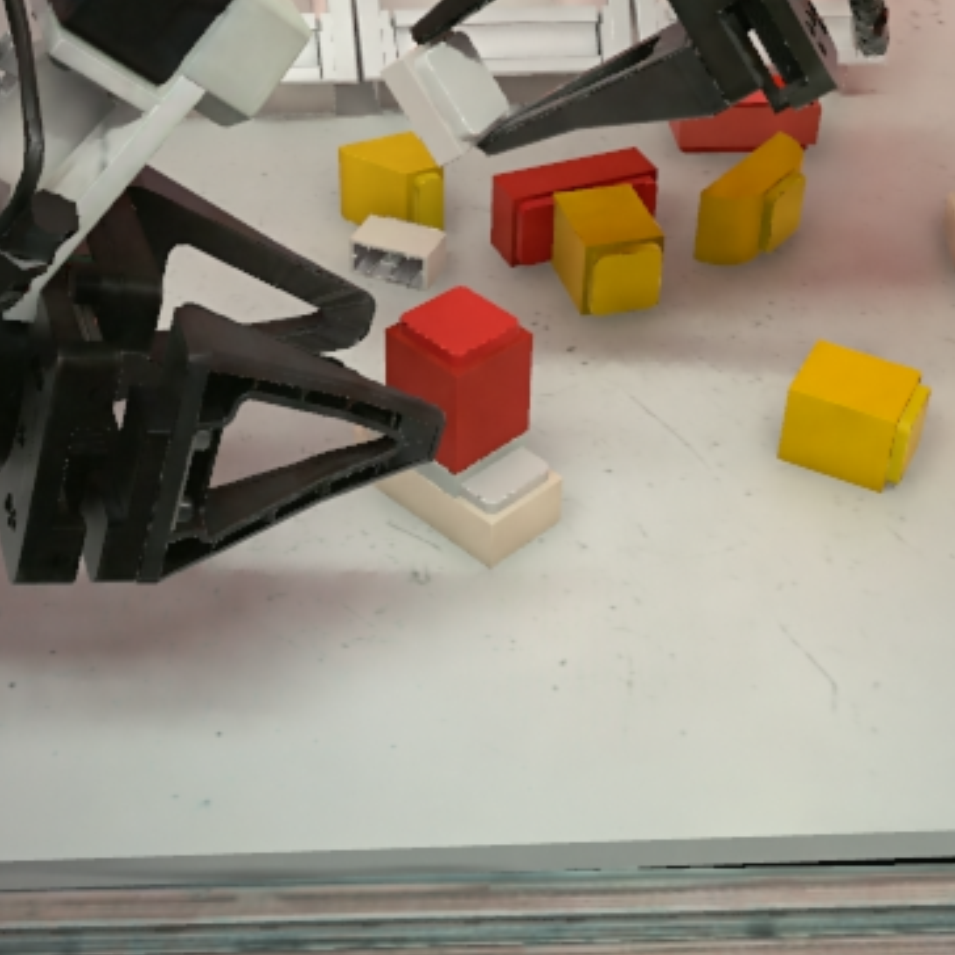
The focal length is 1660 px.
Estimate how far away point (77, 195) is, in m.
0.358
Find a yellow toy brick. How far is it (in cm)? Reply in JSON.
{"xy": [827, 426], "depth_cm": 56.0}
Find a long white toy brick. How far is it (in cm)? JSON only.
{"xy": [533, 489], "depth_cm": 52.2}
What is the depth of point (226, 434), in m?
0.556
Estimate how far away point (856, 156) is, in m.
0.751
